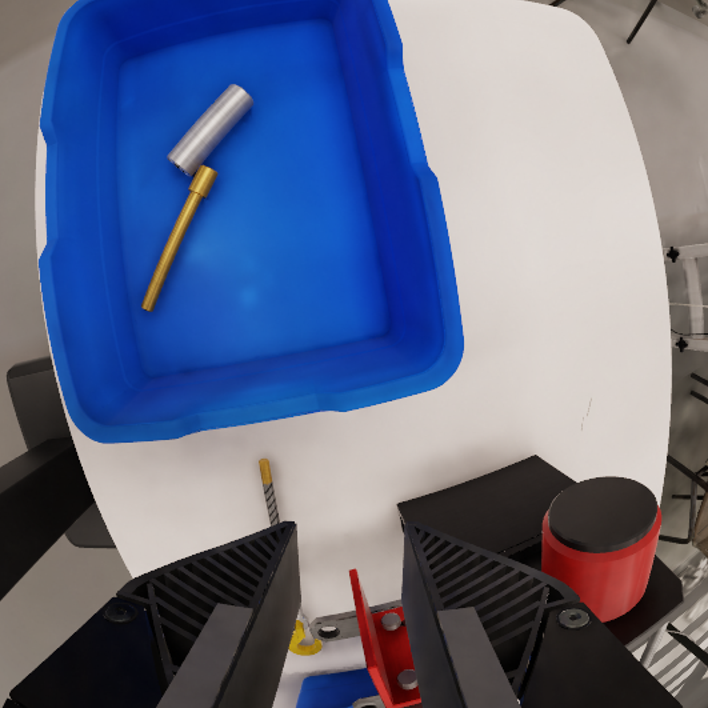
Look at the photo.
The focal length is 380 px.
To line the gripper up with the short metal cylinder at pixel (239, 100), it should move 82 mm left and 227 mm up.
The side-to-side move that centers the gripper on the pin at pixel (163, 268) is 134 mm left.
The Euclidean distance from the gripper fingertips to the spot at pixel (412, 18) is 381 mm.
